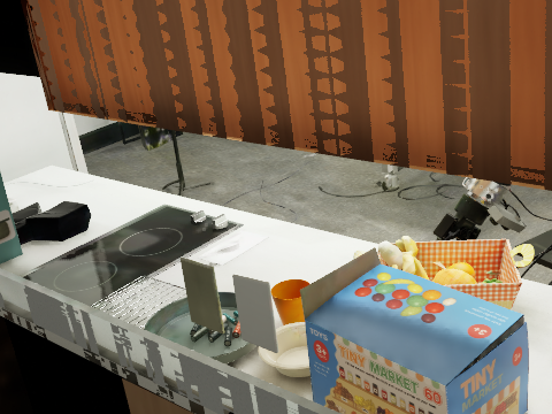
What's the distance to the spot at pixel (31, 6) from the camera position?
=> 3.9 ft
depth from camera for the white paper at (225, 247)
=> 6.0 ft
What's the as-the-crow-flies distance from the white paper at (225, 247) to the spot at pixel (133, 292)?
=> 0.8 ft
From where this photo was taken, how far away is the spot at pixel (490, 202)?
=> 5.5 ft
Which has the larger depth value, the spot at pixel (63, 189) or the spot at pixel (269, 84)?
=> the spot at pixel (63, 189)
distance camera the spot at pixel (133, 292)
=> 5.6 ft
The spot at pixel (460, 213) from the spot at pixel (63, 189), distance?
=> 4.3 ft
Estimate depth: the spot at pixel (285, 128).
=> 3.0 ft
